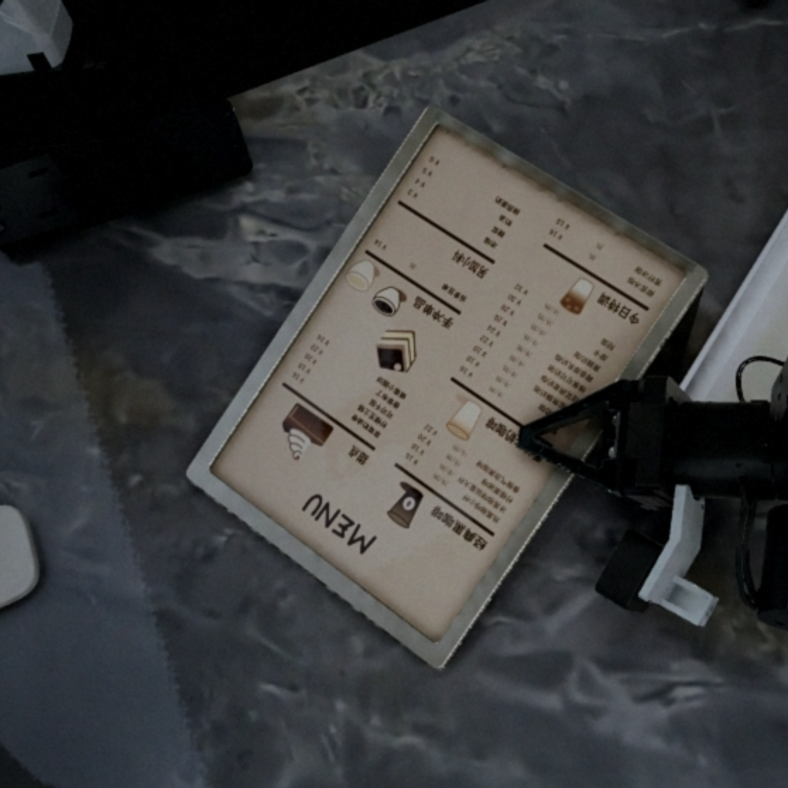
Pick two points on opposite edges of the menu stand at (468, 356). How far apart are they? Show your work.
True size ~ 30.2 cm
Endpoints: (318, 581), (578, 192)
Size in the image = sqrt((578 - 318)**2 + (581 - 192)**2) = 468 px
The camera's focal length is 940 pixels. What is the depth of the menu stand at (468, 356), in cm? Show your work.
Depth = focal length * true size / size in the image = 940 * 30.2 / 468 = 60.7 cm
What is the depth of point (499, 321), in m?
0.608
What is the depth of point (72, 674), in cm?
60.2
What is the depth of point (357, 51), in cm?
76.6
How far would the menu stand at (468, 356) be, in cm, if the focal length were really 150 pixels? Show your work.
Depth = focal length * true size / size in the image = 150 * 30.2 / 468 = 9.7 cm
